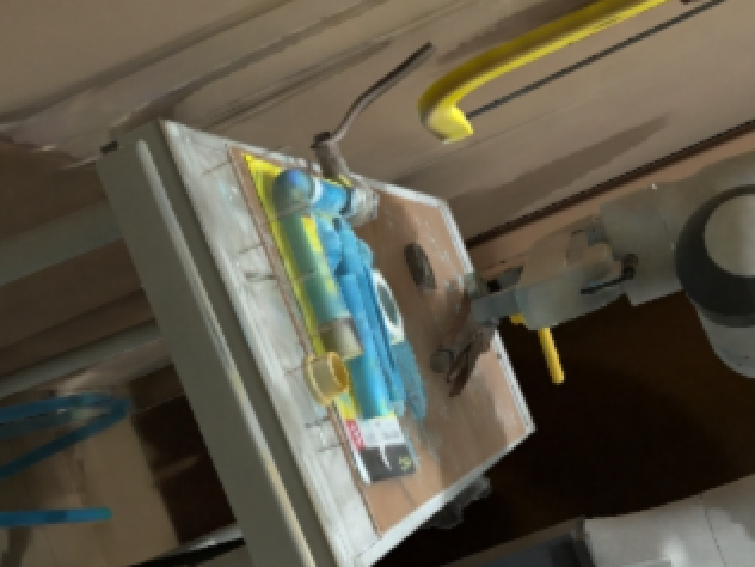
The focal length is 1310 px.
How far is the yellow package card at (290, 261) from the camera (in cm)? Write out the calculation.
Actual size: about 23.0 cm
Edge pixels: (236, 124), (378, 480)
Size in the image = sqrt((378 - 236)^2 + (480 - 124)^2) = 383 px
Distance from the camera = focal length * actual size / size in the image = 1310 * 23.0 / 383 = 78.7 cm
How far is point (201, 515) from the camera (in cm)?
222.9
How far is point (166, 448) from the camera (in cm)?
223.5
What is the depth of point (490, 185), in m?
1.734
